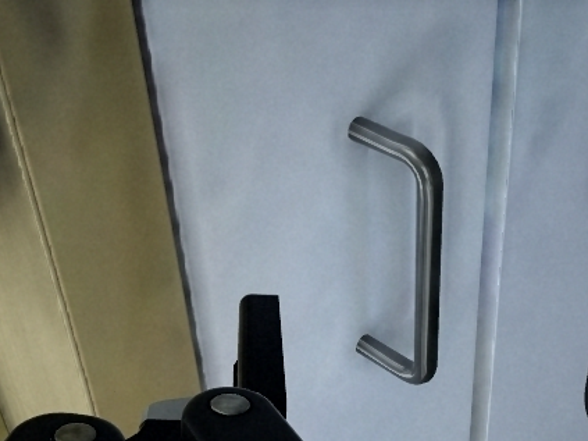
Point (530, 111) — how far ahead of the fingertips along the approach axis?

22.8 centimeters

Tell me the sideways distance I'd have to cover to line up with point (530, 262).

9.7 centimeters to the right

what sideways move puts the gripper in line with point (530, 111)?

8.0 centimeters to the right

what's the forward distance to point (530, 262) from the fingertips along the gripper's axis

25.8 centimeters

